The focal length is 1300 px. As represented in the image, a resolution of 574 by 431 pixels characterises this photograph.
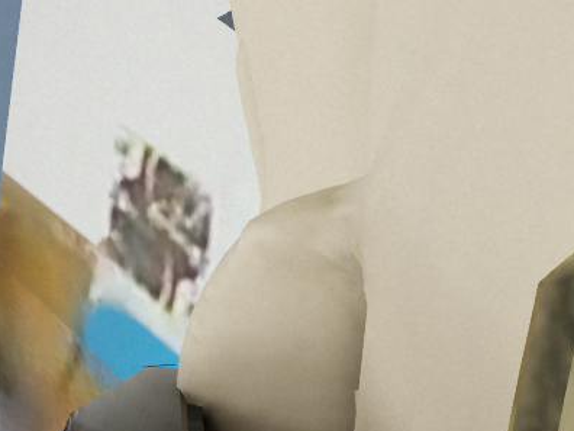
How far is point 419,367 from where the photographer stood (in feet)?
0.229

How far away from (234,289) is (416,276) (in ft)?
0.067

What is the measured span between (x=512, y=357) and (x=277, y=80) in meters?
0.118

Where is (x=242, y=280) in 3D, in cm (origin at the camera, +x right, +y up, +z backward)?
(-0.3, -0.4, -8.7)

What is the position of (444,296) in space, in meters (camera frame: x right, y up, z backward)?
(0.008, -0.004, -0.066)

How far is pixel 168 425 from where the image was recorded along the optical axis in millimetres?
82

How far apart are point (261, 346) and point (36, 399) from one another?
18.83 inches

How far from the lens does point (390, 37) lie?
0.138 metres

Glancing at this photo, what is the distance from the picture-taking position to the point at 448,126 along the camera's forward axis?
0.067m

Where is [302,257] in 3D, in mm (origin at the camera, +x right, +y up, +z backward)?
(1, -3, -83)

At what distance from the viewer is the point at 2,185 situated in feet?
1.809

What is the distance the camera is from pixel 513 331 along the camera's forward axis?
5.8cm

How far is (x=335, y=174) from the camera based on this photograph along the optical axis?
0.541 feet

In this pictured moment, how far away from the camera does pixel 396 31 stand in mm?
136

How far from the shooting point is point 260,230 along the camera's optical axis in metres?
0.085
